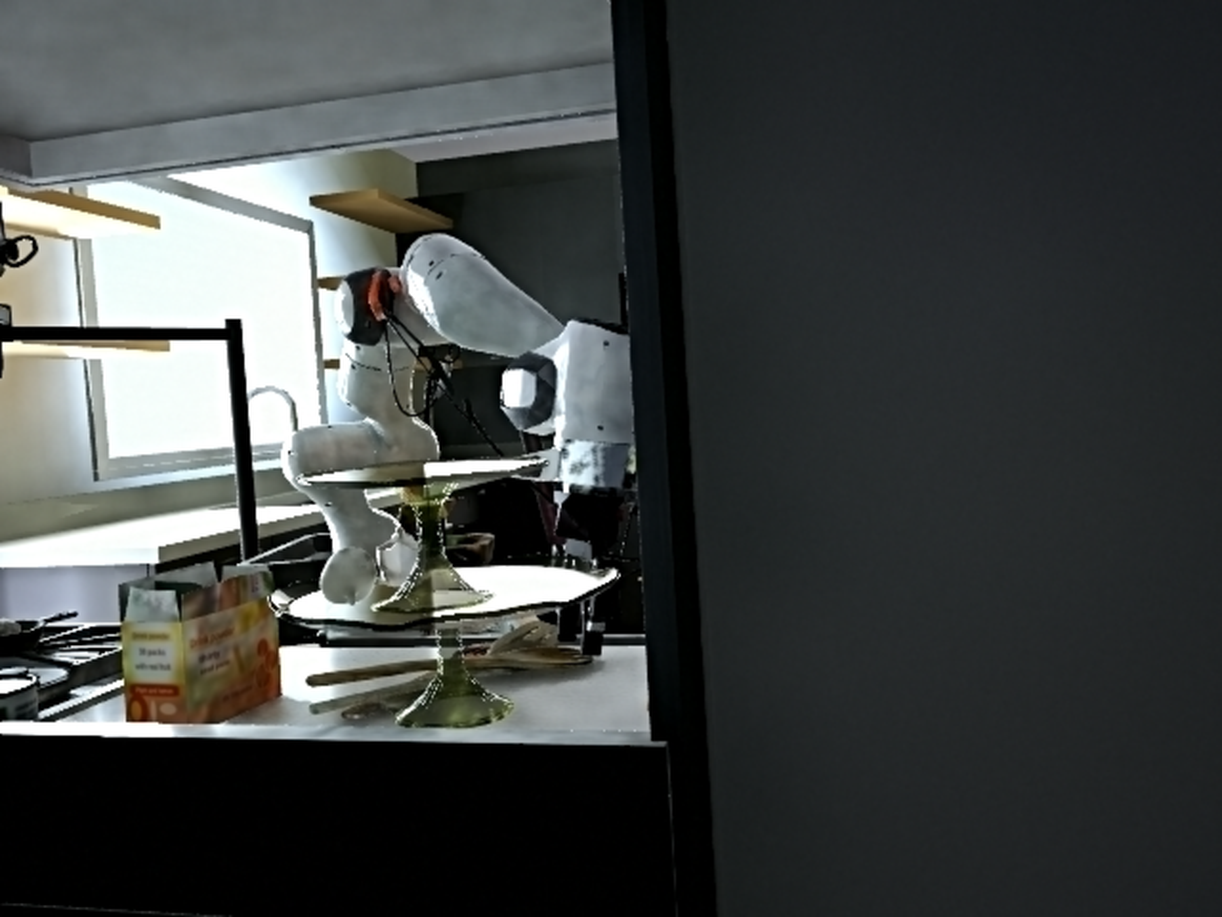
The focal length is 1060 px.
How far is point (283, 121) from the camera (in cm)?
86.8
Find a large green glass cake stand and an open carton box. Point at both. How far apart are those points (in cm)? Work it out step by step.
Large green glass cake stand: pixel (438, 705), depth ≈ 94.0 cm
Open carton box: pixel (233, 631), depth ≈ 100.5 cm
Offset across the image ≈ 21.2 cm
Depth offset = 100.5 − 94.0 = 6.5 cm
Distance = √(offset across the image² + depth offset²) = √(21.2² + 6.5²) = 22.2 cm
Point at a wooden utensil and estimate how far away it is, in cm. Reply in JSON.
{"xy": [510, 658], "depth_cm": 109.8}
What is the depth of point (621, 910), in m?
0.536
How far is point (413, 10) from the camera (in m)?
0.678
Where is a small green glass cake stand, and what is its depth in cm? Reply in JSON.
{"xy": [436, 591], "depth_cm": 89.8}
